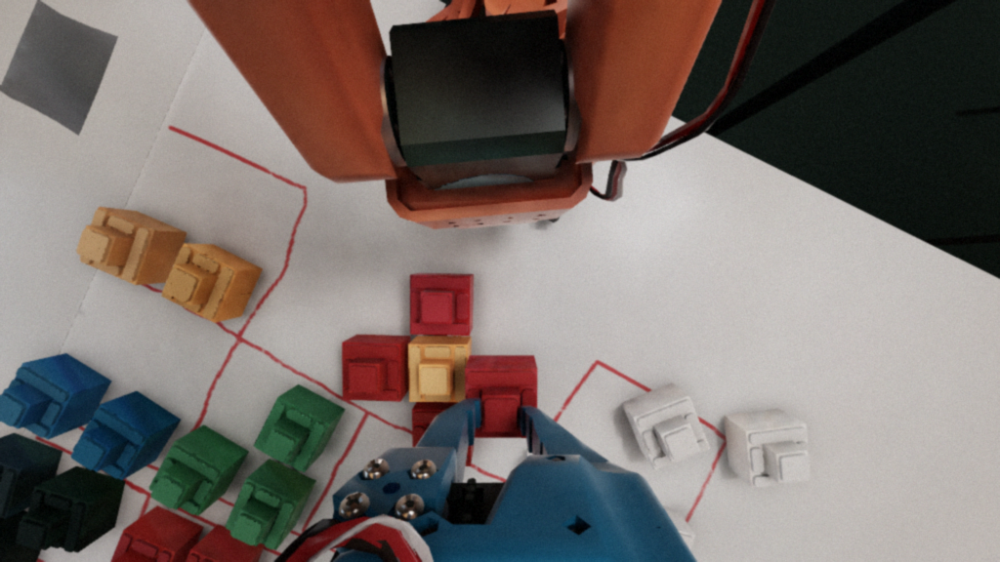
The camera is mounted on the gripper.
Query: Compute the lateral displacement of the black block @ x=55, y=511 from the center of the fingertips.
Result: left by 24.3 centimeters
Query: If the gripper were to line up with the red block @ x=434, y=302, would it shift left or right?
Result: left
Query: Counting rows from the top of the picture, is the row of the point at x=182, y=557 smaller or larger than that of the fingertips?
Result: larger
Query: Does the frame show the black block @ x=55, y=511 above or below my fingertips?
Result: below
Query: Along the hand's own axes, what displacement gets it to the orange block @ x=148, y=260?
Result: left by 18.4 centimeters; up by 6.2 centimeters; forward by 4.5 centimeters
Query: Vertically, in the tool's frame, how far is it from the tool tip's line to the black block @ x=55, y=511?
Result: down by 7.8 centimeters
